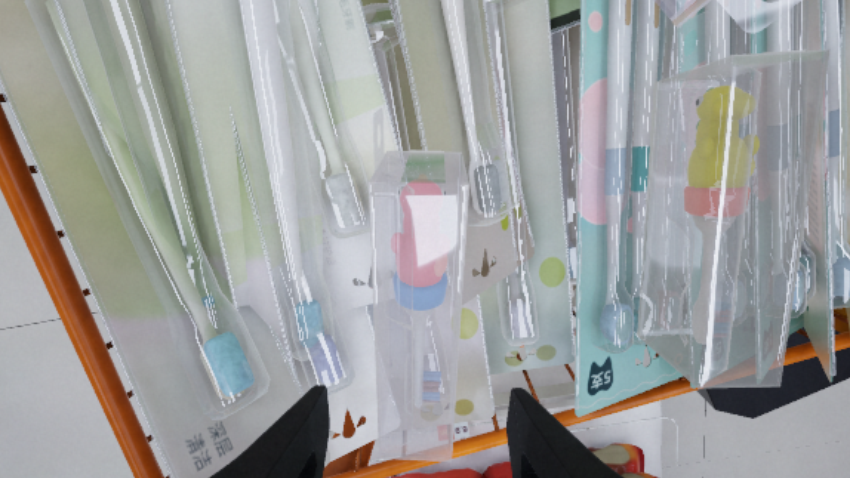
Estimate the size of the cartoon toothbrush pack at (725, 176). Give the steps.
Real size: about 12.0 cm
Edges: (695, 386), (743, 54)
Size in the image = sqrt((743 - 695)^2 + (386 - 54)^2) = 335 px
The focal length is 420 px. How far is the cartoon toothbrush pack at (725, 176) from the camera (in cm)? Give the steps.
Depth = focal length * real size / size in the image = 420 * 12.0 / 335 = 15.0 cm
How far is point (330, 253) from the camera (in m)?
0.197
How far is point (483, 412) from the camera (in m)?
0.263
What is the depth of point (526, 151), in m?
0.243
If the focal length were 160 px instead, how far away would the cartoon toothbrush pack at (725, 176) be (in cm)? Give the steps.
Depth = focal length * real size / size in the image = 160 * 12.0 / 335 = 5.7 cm
